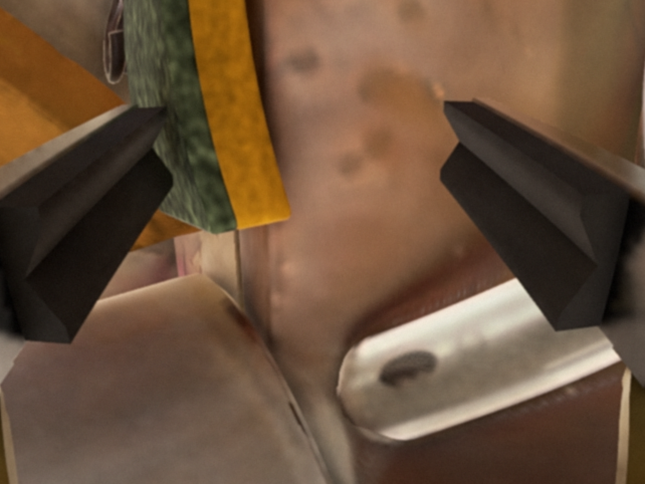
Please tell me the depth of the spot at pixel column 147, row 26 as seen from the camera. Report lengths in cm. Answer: 12 centimeters
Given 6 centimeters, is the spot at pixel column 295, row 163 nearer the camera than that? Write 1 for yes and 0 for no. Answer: 0
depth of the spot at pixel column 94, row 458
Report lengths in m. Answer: 0.12 meters
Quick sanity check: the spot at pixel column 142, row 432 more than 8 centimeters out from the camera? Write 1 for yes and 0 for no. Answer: 1
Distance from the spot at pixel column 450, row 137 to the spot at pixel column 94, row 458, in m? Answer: 0.14 meters
